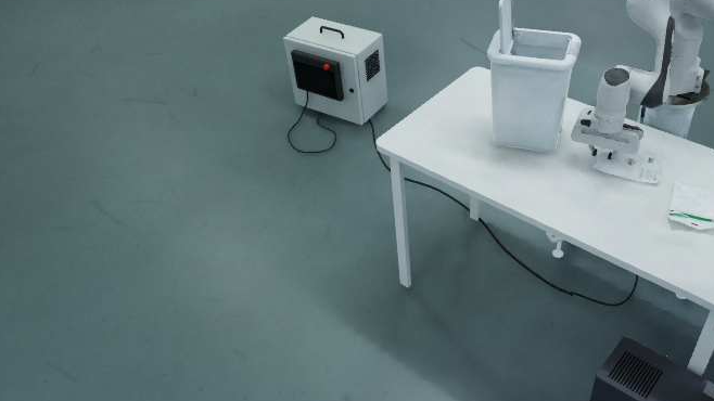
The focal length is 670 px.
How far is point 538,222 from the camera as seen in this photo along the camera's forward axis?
1.896 m

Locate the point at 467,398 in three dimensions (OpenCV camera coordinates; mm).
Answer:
(388, 697, 2332)

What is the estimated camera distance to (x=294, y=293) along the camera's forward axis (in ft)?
9.101

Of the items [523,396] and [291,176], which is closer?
[523,396]

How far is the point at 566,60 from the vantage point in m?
1.883

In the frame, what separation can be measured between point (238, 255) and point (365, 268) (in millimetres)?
579

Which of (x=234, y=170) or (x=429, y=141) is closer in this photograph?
(x=429, y=141)

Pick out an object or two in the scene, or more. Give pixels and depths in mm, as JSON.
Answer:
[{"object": "control box", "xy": [323, 74], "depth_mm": 3423}, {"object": "white plastic bag", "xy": [686, 205], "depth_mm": 1861}, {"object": "white trash can", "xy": [536, 79], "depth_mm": 1947}]

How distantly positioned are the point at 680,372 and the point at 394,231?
1.397 meters

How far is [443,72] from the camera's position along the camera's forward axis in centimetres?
392.7

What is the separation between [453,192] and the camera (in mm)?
3136

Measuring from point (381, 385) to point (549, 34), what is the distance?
133.9 centimetres

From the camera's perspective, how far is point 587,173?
2.021 m

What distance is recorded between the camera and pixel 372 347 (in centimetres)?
253.3

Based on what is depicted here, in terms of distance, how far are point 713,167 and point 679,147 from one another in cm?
12.3

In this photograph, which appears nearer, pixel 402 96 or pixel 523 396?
pixel 523 396

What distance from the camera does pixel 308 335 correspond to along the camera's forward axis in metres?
2.606

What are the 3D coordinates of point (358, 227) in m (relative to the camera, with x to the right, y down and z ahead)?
(0.008, 0.121, 3.026)
